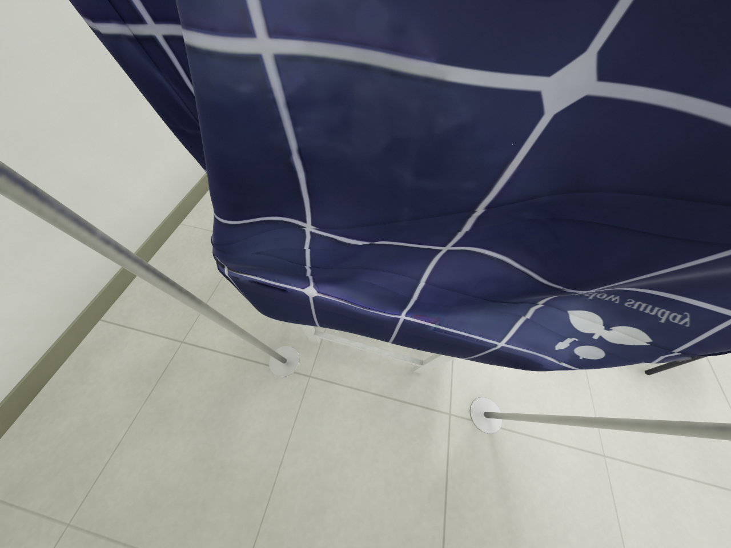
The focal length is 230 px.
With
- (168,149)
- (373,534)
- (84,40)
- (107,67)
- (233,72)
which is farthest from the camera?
(168,149)

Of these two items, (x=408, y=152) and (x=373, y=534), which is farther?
(x=373, y=534)

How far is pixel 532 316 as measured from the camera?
0.308 meters

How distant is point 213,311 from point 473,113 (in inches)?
21.40

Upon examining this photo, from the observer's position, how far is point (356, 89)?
13.0cm

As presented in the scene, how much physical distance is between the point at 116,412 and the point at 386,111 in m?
1.399

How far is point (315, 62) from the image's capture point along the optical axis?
120 millimetres

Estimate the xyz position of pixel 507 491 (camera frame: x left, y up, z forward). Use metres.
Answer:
(-0.512, -0.785, 0.844)

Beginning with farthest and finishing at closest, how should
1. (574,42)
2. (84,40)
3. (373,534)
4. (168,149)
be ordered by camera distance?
(168,149)
(84,40)
(373,534)
(574,42)

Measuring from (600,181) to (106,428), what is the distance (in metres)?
1.492

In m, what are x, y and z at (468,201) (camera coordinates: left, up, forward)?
(-0.080, 0.056, 0.181)

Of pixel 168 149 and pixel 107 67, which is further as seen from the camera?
pixel 168 149

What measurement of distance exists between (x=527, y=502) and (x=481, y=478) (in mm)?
165

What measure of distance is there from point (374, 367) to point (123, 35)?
1062mm

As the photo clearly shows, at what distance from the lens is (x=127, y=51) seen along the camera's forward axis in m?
0.183

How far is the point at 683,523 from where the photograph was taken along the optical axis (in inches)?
32.35

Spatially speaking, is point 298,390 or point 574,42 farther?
point 298,390

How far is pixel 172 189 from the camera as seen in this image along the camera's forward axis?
4.219 feet

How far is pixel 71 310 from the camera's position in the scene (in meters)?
0.979

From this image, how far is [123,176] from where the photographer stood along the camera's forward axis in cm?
105.1

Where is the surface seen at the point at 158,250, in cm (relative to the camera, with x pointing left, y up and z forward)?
(113.0, 12.9, 127.5)

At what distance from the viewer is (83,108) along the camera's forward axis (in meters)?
0.879

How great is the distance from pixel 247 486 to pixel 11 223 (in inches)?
46.79
